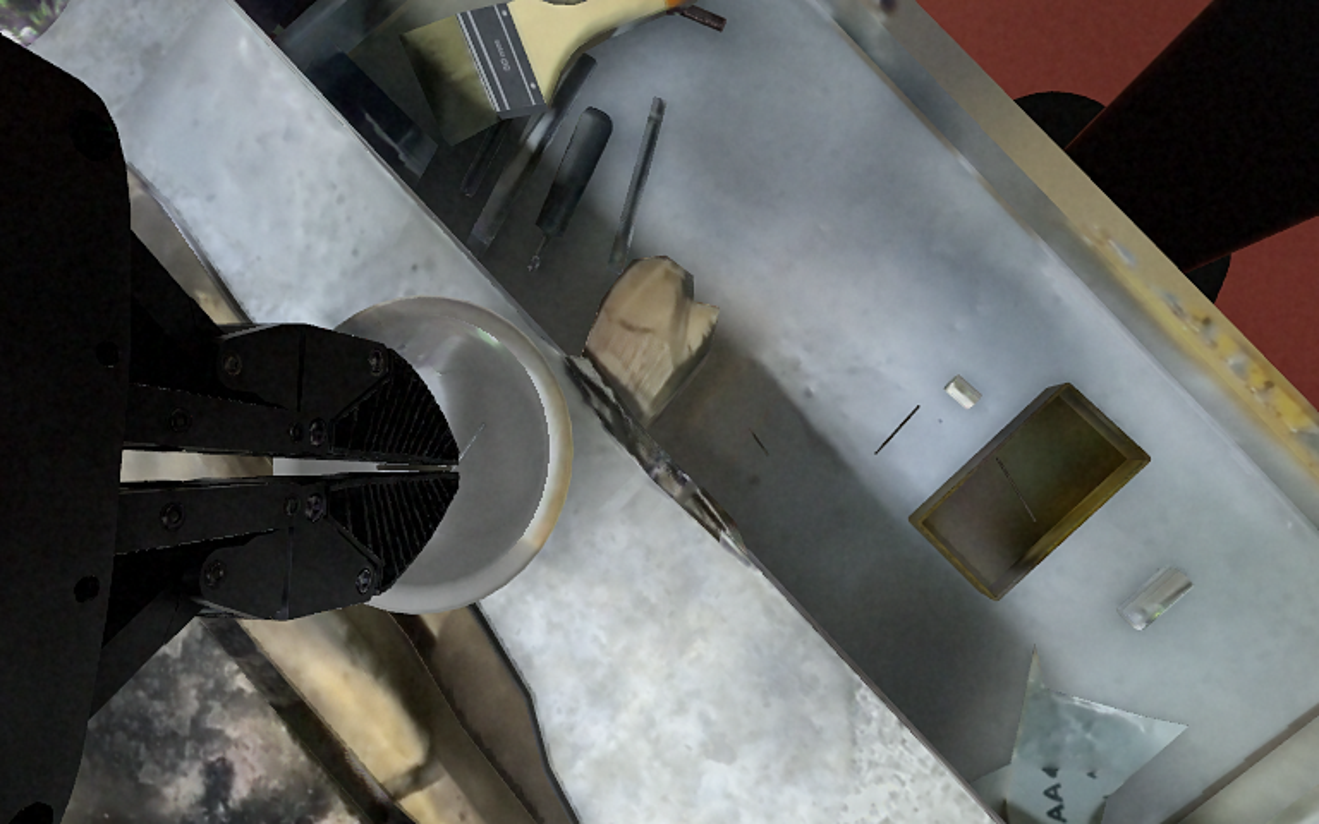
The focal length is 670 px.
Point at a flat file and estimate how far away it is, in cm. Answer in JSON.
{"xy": [632, 212], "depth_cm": 46.4}
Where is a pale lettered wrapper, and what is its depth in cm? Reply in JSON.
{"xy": [1069, 730], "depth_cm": 40.4}
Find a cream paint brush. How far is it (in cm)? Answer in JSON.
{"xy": [528, 42], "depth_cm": 45.5}
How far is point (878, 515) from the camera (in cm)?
43.0
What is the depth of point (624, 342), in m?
0.259
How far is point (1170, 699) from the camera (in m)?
0.400
